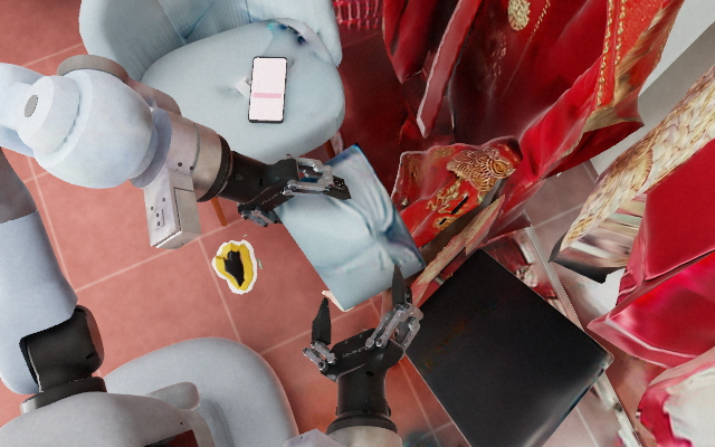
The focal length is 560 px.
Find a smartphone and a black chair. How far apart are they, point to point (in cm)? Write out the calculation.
Smartphone: at (261, 111), depth ≈ 135.5 cm
Black chair: at (483, 377), depth ≈ 124.2 cm
Difference across the image ≈ 79.8 cm
Depth difference = 135.5 - 124.2 = 11.3 cm
Total distance = √(difference across the image² + depth difference²) = √(79.8² + 11.3²) = 80.6 cm
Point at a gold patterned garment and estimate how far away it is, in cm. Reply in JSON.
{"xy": [620, 220], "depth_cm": 73.9}
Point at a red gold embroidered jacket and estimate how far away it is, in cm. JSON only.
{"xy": [441, 170], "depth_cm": 92.9}
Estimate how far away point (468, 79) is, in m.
1.031
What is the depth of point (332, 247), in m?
0.647
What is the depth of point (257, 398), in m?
1.427
